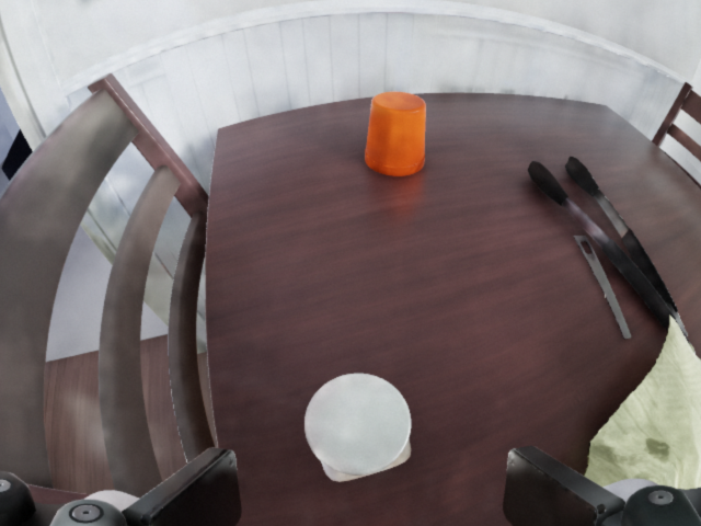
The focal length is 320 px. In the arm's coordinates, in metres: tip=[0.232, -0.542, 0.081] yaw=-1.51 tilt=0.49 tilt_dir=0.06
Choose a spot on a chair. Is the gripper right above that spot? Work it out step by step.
Chair: pixel (26, 279)
Spot straight below the gripper: (367, 477)
Gap right in the picture ≈ -0.231 m
Gap up in the picture ≈ 0.075 m
Picture right, in the arm's axes = (cos(yaw), sin(yaw)) = (cos(-1.51), sin(-1.51)) = (0.061, -0.998)
Picture up, in the arm's axes = (-sin(yaw), cos(yaw)) = (0.998, 0.061)
Move = gap right · picture right + gap up · picture up = -0.231 · (0.061, -0.998) + 0.075 · (0.998, 0.061) = (0.061, 0.235) m
New position = tip + move = (0.232, -0.542) + (0.061, 0.235) = (0.293, -0.307) m
Length of the move = √(0.061² + 0.235²) = 0.243 m
Lined up (within 0.02 m)? 0.243 ≥ 0.02, so no
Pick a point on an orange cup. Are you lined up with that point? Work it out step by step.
Orange cup: pixel (403, 124)
Spot straight below the gripper: (367, 477)
Gap right in the picture ≈ 0.041 m
Gap up in the picture ≈ 0.322 m
Picture right, in the arm's axes = (cos(yaw), sin(yaw)) = (cos(-1.51), sin(-1.51)) = (0.061, -0.998)
Picture up, in the arm's axes = (-sin(yaw), cos(yaw)) = (0.998, 0.061)
Move = gap right · picture right + gap up · picture up = 0.041 · (0.061, -0.998) + 0.322 · (0.998, 0.061) = (0.324, -0.021) m
New position = tip + move = (0.232, -0.542) + (0.324, -0.021) = (0.556, -0.563) m
Length of the move = √(0.324² + (-0.021)²) = 0.325 m
Lined up (within 0.02 m)? 0.325 ≥ 0.02, so no
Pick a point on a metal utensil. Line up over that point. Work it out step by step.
Metal utensil: pixel (613, 306)
Spot straight below the gripper: (367, 477)
Gap right in the picture ≈ 0.256 m
Gap up in the picture ≈ 0.129 m
Picture right, in the arm's axes = (cos(yaw), sin(yaw)) = (cos(-1.51), sin(-1.51)) = (0.061, -0.998)
Picture up, in the arm's axes = (-sin(yaw), cos(yaw)) = (0.998, 0.061)
Move = gap right · picture right + gap up · picture up = 0.256 · (0.061, -0.998) + 0.129 · (0.998, 0.061) = (0.144, -0.248) m
New position = tip + move = (0.232, -0.542) + (0.144, -0.248) = (0.376, -0.790) m
Length of the move = √(0.144² + (-0.248)²) = 0.287 m
Lined up before the move (within 0.02 m)? 0.287 ≥ 0.02, so no
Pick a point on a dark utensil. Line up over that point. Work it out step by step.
Dark utensil: pixel (648, 293)
Spot straight below the gripper: (367, 477)
Gap right in the picture ≈ 0.310 m
Gap up in the picture ≈ 0.134 m
Picture right, in the arm's axes = (cos(yaw), sin(yaw)) = (cos(-1.51), sin(-1.51)) = (0.061, -0.998)
Picture up, in the arm's axes = (-sin(yaw), cos(yaw)) = (0.998, 0.061)
Move = gap right · picture right + gap up · picture up = 0.310 · (0.061, -0.998) + 0.134 · (0.998, 0.061) = (0.153, -0.301) m
New position = tip + move = (0.232, -0.542) + (0.153, -0.301) = (0.385, -0.843) m
Length of the move = √(0.153² + (-0.301)²) = 0.338 m
Lined up before the move (within 0.02 m)? 0.338 ≥ 0.02, so no
